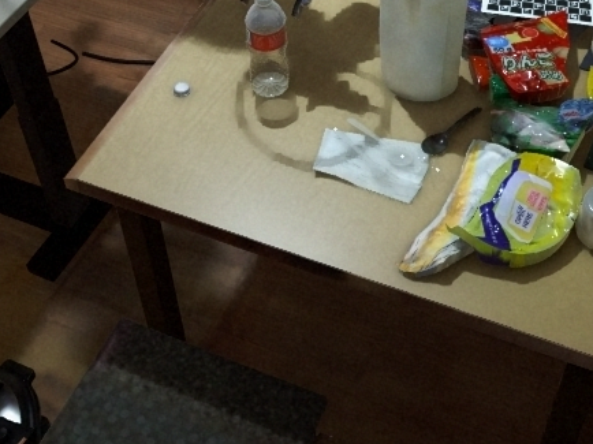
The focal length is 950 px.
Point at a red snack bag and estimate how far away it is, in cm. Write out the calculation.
Pixel: (523, 49)
Edge pixels: (494, 69), (568, 52)
Size in pixels = √((568 − 494)² + (69 − 52)²) = 76 px
Physical size ≈ 13.3 cm
Distance from the camera = focal length × physical size ÷ size in pixels = 950 × 13.3 ÷ 76 = 166.2 cm
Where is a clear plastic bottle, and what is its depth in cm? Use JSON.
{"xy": [269, 74], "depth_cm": 157.2}
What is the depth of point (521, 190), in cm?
139.7
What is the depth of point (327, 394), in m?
2.05
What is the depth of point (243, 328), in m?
2.17
